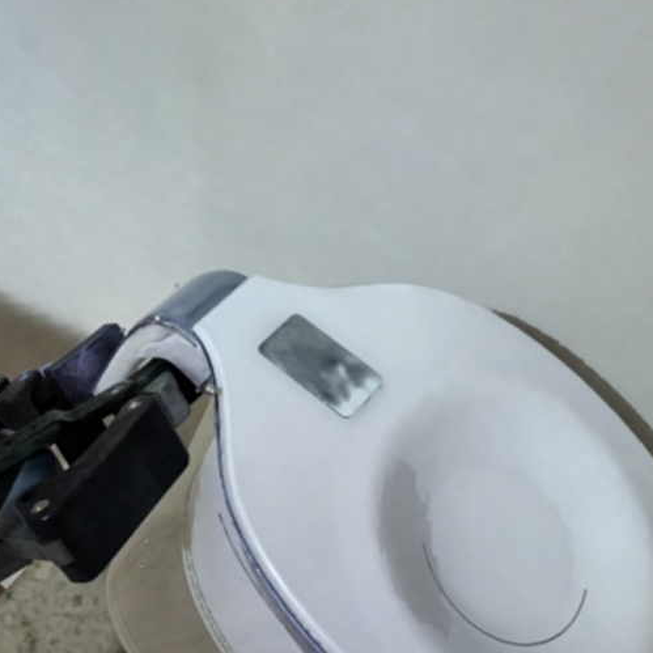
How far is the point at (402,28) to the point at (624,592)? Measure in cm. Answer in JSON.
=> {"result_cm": 22.9}
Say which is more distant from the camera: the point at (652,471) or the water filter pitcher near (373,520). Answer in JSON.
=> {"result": "point at (652,471)"}
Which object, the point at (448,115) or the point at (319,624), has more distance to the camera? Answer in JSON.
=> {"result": "point at (448,115)"}
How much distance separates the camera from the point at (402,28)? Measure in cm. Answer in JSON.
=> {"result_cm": 33.9}
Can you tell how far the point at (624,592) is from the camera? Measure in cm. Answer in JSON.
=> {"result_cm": 26.8}
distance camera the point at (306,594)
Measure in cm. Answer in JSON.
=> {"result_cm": 21.8}
